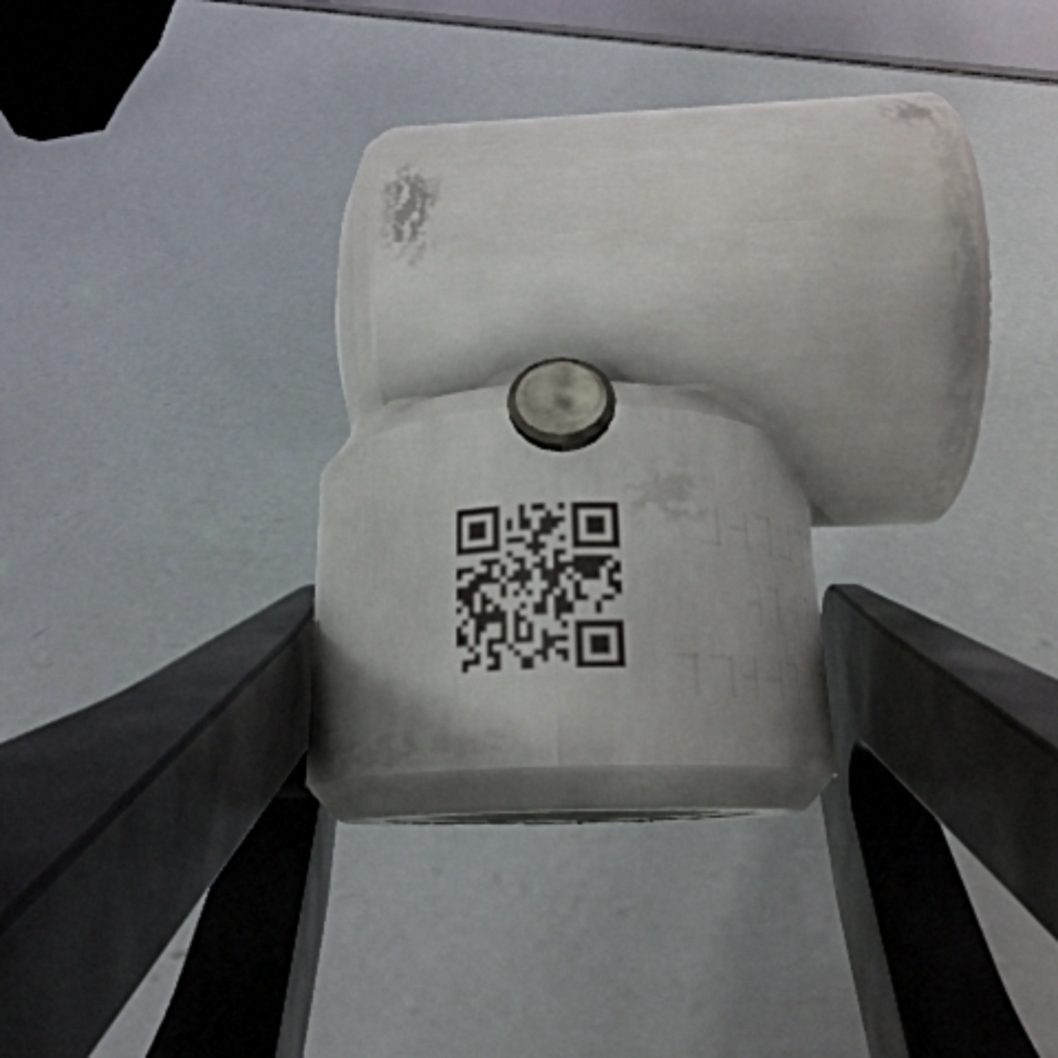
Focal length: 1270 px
[request] For my lab report, what is the width of the pipe fitting (centimetres)?
[reply] 4.6 centimeters
[request] What is the distance between the camera and the pipe fitting (centimetres)?
[reply] 8.8 centimeters
